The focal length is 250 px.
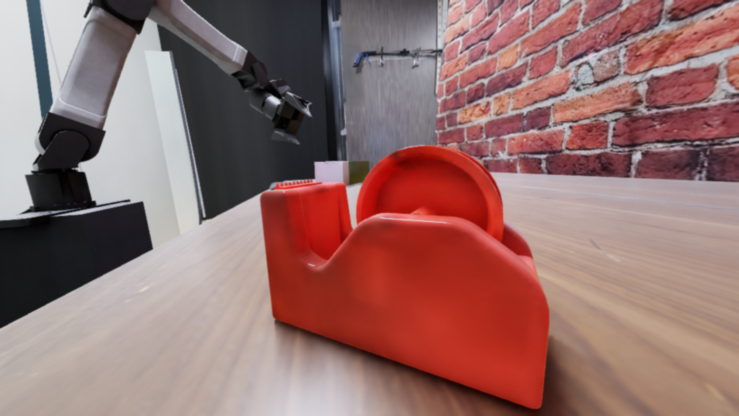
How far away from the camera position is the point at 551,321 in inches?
3.23

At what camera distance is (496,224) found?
0.189ft

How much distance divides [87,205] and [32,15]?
1.162 metres

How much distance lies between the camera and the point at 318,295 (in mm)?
76

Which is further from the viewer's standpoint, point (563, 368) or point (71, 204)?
point (71, 204)

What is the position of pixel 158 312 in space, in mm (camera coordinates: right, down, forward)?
(-83, 41, 97)

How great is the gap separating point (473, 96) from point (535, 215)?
0.902m

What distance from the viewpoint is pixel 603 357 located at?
6.7cm

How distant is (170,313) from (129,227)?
1.675ft

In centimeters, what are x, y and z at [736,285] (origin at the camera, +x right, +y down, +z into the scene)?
(14.5, 3.1, 9.8)

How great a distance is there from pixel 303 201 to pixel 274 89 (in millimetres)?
746

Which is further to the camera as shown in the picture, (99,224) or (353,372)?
(99,224)

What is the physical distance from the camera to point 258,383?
2.49 inches

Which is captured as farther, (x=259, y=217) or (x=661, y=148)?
(x=661, y=148)

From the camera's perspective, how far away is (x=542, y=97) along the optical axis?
0.685 meters

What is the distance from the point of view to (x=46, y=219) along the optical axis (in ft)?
1.151

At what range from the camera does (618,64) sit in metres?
0.508
